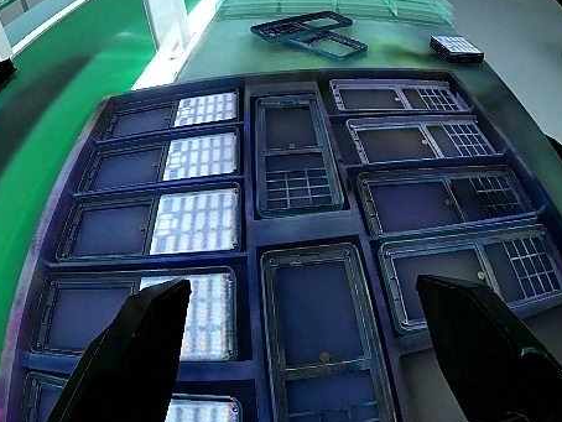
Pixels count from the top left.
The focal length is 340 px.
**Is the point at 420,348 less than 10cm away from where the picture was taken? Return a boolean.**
false

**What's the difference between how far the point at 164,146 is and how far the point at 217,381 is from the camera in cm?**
11cm

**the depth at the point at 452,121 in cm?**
27cm

